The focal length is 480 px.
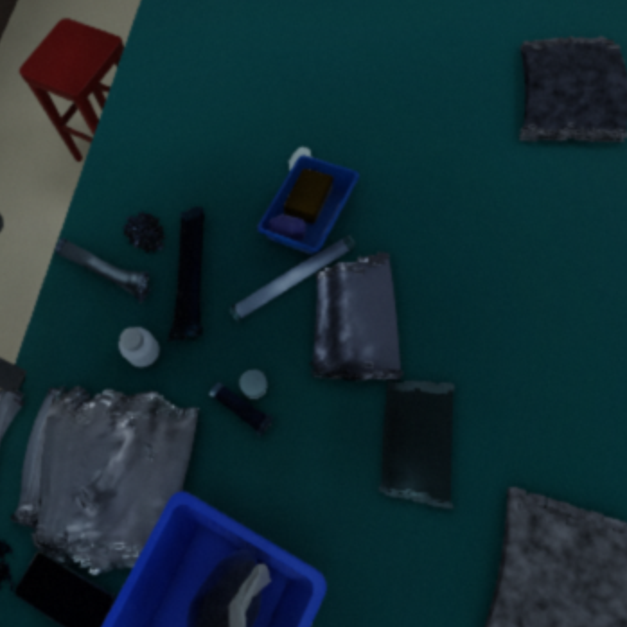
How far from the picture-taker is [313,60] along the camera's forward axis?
1191mm

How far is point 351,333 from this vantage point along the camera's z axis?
90.3 cm

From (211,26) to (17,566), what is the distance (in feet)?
4.253

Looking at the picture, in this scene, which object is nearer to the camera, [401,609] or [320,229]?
[401,609]

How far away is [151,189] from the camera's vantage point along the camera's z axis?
104.0cm

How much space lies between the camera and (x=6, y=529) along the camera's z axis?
74.4 cm

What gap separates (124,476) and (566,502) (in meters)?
0.727

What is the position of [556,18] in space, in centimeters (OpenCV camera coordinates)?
(49.6, -63.6, 124.2)

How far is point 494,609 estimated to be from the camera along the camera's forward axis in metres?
0.738

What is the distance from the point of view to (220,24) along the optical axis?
1236 millimetres

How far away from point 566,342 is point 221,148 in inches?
31.06

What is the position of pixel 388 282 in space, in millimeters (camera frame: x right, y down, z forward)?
(119, -49, 953)

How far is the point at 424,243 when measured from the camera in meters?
1.008

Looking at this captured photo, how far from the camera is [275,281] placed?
37.71 inches

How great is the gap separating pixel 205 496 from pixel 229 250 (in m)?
0.492

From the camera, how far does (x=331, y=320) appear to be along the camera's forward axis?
0.916m

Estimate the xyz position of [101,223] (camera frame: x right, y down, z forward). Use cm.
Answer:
(-48.6, -19.5, 100.1)

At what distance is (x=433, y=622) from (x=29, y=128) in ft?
7.987

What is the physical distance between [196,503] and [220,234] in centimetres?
55.7
